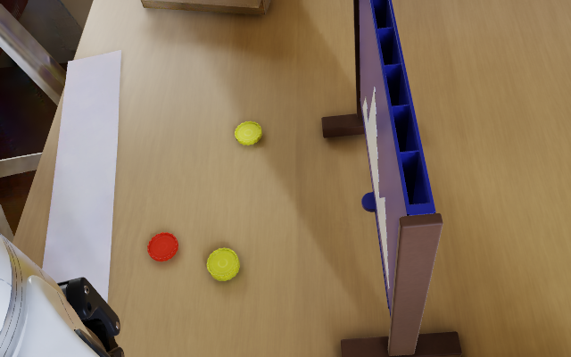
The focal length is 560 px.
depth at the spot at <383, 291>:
53 centimetres
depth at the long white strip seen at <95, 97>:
72 centimetres
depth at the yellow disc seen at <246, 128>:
66 centimetres
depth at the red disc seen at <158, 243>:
58 centimetres
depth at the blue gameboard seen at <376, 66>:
39 centimetres
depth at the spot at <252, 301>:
54 centimetres
